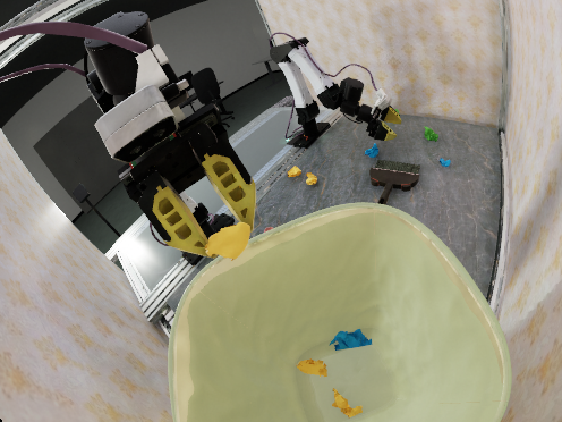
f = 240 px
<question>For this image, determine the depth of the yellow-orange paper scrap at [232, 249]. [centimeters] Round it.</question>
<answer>16 cm</answer>
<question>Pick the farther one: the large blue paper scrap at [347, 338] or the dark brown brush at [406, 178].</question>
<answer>the dark brown brush</answer>
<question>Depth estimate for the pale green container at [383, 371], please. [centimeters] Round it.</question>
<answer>33 cm</answer>
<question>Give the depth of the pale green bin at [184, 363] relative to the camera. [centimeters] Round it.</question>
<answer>18 cm</answer>
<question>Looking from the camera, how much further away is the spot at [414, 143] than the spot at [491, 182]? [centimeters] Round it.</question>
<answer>23 cm</answer>
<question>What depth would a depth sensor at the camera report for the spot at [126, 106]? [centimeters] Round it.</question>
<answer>10 cm</answer>
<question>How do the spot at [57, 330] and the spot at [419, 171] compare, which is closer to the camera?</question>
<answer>the spot at [57, 330]</answer>
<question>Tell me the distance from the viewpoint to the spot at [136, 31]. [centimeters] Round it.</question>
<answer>12 cm</answer>
